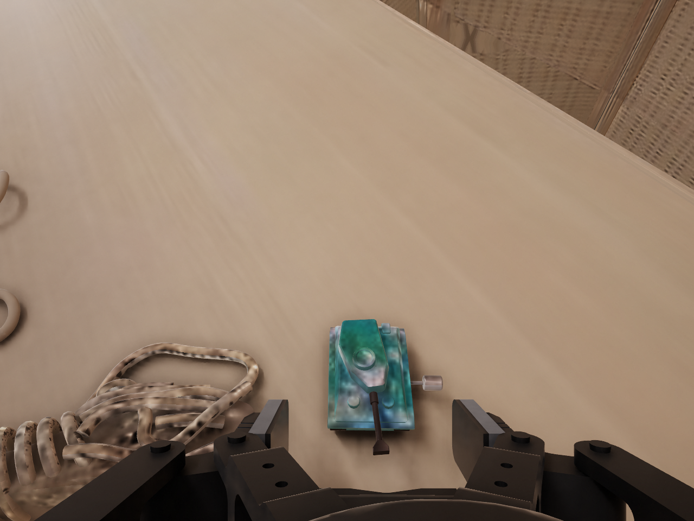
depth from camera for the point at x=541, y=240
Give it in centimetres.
26.8 cm

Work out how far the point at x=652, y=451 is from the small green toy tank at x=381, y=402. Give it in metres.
0.115 m

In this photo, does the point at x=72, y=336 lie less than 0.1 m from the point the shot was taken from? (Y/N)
N

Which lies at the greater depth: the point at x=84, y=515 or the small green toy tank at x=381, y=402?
the small green toy tank at x=381, y=402

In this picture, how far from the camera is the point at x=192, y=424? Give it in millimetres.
175 mm

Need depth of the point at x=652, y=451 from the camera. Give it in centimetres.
19.1 cm

